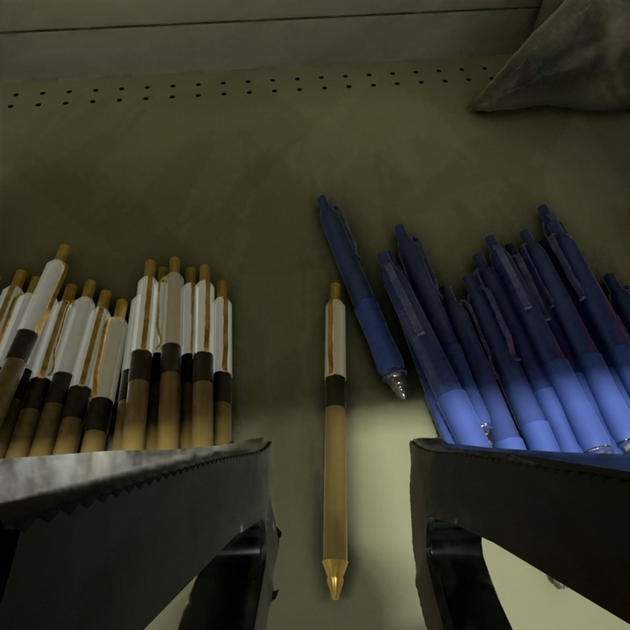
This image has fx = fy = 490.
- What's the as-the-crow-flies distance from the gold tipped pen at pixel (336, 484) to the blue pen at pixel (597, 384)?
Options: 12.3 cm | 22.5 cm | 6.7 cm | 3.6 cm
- 12.3 cm
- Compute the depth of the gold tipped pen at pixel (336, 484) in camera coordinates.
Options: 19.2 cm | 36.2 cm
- 19.2 cm
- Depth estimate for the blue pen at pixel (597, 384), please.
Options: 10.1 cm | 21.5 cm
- 21.5 cm
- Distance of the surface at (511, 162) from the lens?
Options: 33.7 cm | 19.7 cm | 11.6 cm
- 33.7 cm
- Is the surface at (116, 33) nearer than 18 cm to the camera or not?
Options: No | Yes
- No
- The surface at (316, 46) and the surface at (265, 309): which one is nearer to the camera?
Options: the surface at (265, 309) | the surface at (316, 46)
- the surface at (265, 309)
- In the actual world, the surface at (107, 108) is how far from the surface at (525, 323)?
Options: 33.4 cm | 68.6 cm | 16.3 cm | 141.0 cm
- 33.4 cm
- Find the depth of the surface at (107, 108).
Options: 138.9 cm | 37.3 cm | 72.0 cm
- 37.3 cm
